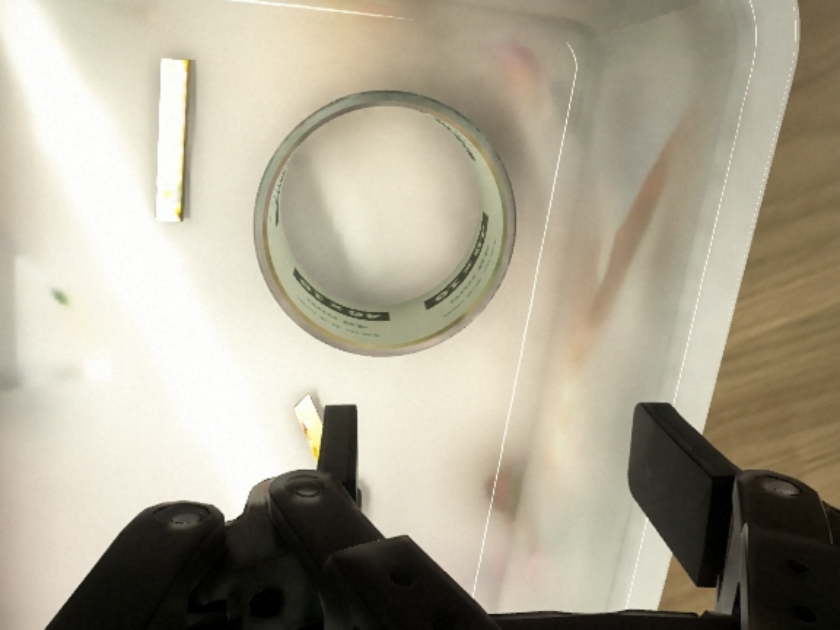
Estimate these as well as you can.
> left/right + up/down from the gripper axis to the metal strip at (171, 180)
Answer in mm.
The gripper should go 99 millimetres to the left and 47 millimetres up.
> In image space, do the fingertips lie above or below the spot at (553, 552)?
In the image, the fingertips are above the spot at (553, 552).
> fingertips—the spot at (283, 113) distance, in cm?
Something like 15.3 centimetres.
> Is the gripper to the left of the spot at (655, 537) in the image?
yes
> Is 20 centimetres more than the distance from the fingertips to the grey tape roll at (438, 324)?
yes
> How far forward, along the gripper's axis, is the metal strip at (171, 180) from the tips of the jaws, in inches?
Around 4.6 inches forward.
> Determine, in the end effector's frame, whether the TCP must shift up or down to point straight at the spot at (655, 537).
In the tool frame, the vertical direction toward the spot at (655, 537) is down.
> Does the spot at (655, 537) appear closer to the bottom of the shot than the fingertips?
Yes.
